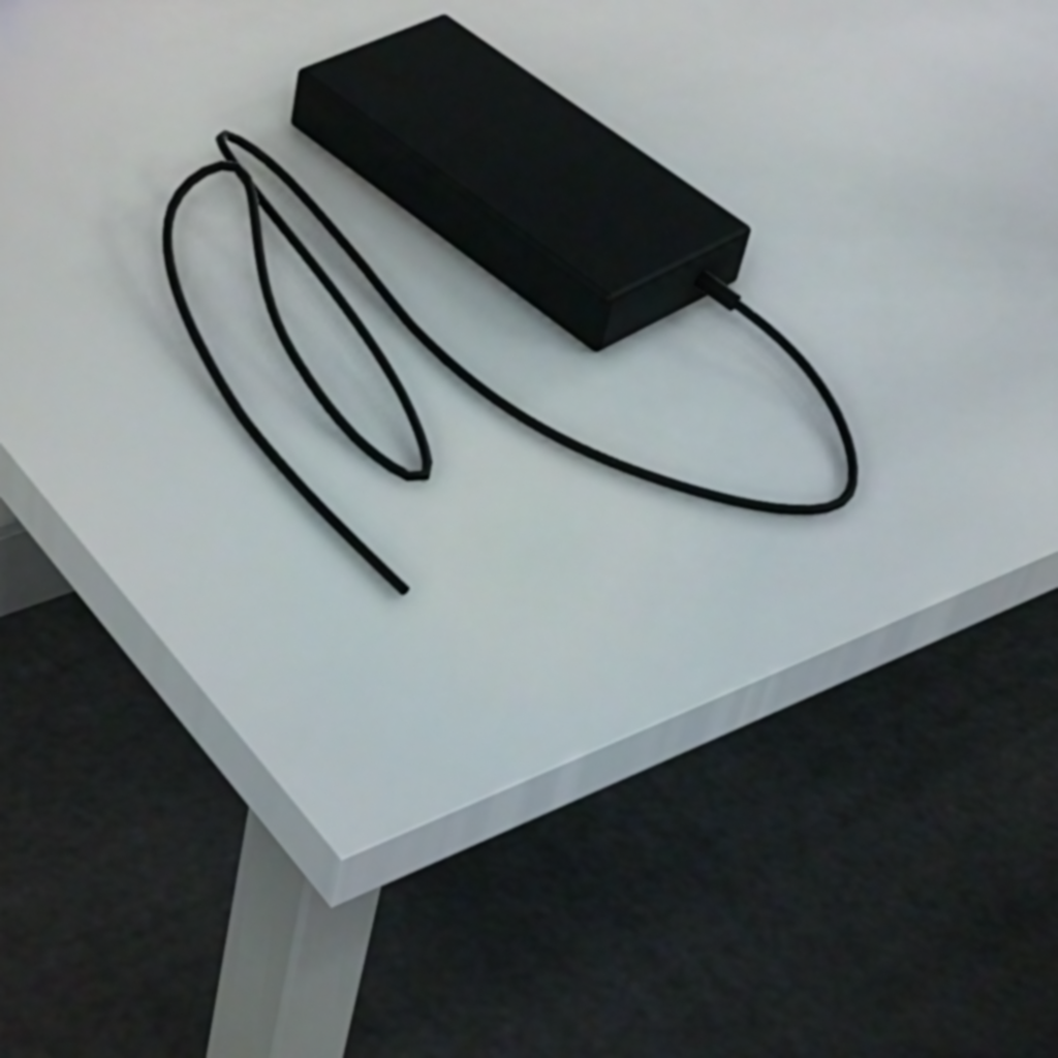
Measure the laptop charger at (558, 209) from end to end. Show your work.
True size: about 19.1 cm
Edge pixels: (336, 54), (693, 303)
Size in pixels = sqrt((693 - 336)^2 + (303 - 54)^2) = 435 px
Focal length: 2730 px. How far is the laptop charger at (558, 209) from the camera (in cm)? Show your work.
Distance from the camera = focal length * true size / size in pixels = 2730 * 19.1 / 435 = 119.9 cm
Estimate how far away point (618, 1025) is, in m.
1.805
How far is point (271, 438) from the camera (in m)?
1.025
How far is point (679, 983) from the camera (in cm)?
184.1
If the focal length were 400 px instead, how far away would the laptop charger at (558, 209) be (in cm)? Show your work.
Distance from the camera = focal length * true size / size in pixels = 400 * 19.1 / 435 = 17.6 cm
